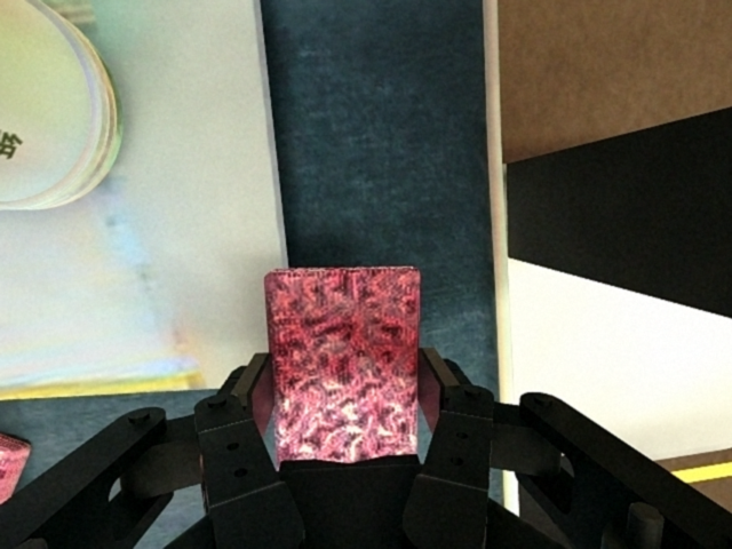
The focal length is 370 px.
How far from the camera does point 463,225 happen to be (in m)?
0.196

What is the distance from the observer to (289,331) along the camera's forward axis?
0.471ft

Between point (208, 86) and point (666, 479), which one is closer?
point (666, 479)

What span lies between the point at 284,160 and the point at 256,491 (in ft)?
0.499

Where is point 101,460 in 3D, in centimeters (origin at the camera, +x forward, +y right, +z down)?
(8.1, -5.8, 4.1)

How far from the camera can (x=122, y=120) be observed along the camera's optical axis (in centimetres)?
15.0

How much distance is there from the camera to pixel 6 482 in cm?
19.1

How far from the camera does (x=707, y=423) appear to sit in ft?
2.182

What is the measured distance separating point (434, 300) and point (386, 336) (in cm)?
6.3

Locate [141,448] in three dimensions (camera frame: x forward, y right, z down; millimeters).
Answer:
(89, -54, 42)

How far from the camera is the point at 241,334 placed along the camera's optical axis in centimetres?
17.1

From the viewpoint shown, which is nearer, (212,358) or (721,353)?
(212,358)

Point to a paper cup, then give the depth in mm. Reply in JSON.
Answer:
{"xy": [81, 180], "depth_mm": 143}

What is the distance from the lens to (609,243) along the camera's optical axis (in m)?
0.359

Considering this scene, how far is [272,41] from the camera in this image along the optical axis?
0.172m

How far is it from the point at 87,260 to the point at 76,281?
0.011 meters

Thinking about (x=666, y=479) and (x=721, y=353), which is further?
(x=721, y=353)

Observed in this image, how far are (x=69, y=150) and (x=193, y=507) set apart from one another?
7.56 inches
